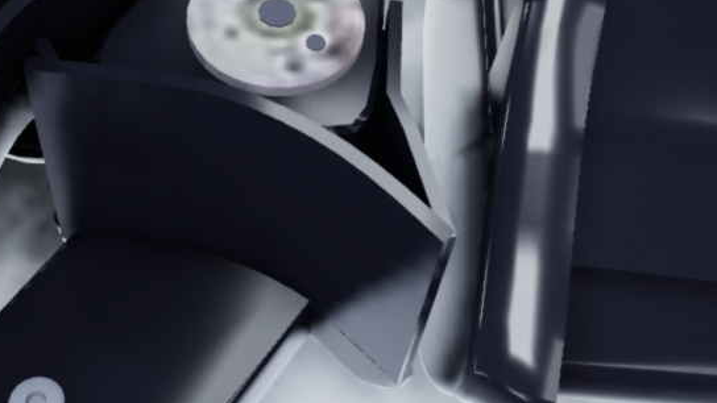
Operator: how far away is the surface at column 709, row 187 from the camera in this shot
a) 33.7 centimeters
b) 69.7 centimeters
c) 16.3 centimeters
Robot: c) 16.3 centimeters
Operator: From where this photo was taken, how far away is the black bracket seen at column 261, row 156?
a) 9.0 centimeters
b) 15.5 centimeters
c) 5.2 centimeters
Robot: b) 15.5 centimeters
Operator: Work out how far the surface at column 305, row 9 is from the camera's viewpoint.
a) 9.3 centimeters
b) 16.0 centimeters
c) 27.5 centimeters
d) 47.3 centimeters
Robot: b) 16.0 centimeters
